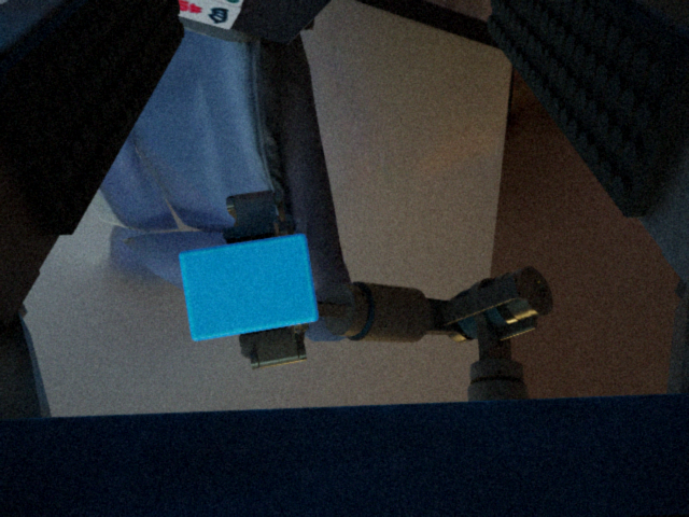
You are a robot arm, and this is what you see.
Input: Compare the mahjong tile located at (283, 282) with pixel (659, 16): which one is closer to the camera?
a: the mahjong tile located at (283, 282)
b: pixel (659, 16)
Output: b
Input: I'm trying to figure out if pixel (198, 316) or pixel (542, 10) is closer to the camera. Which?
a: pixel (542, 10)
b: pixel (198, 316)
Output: a
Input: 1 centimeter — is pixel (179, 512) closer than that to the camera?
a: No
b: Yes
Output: a
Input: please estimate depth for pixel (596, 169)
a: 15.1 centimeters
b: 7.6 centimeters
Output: b
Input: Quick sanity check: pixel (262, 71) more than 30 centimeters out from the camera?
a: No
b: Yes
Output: b
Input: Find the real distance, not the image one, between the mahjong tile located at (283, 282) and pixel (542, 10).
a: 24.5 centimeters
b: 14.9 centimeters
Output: b
